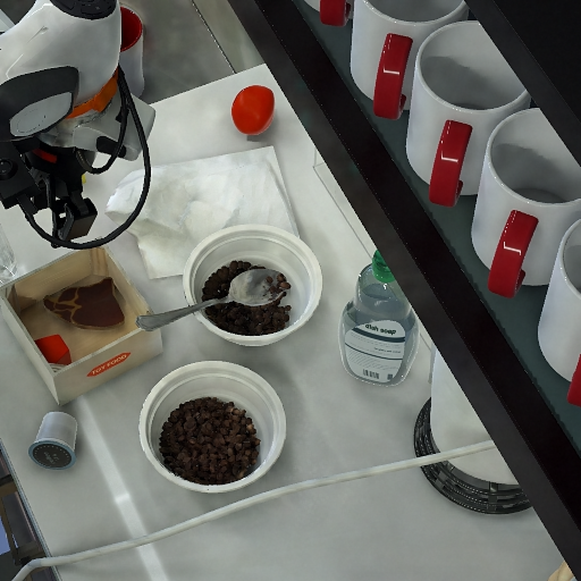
> In this picture, how far from the camera is the dish soap bottle at (376, 316)? Report lengths in metres. A rough figure will do.
about 1.7 metres
> In this picture, how far from the camera is the white bowl at (280, 255)? Report lengths in metres. A rough figure will do.
about 1.9 metres
> In this picture, how far from the camera is the coffee beans at (216, 407)? Report lengths in metres. A rough figure will do.
about 1.8 metres
> In this picture, how far from the camera is the coffee pod at (56, 428)? Report lengths in metres. A rough figure will do.
about 1.8 metres
> In this picture, how far from the camera is the metal spoon at (247, 280)? Report lengths in metres. A rough figure will do.
about 1.9 metres
> In this picture, how far from the camera is point (510, 326)? Report lengths in metres. A rough figure will do.
about 1.1 metres
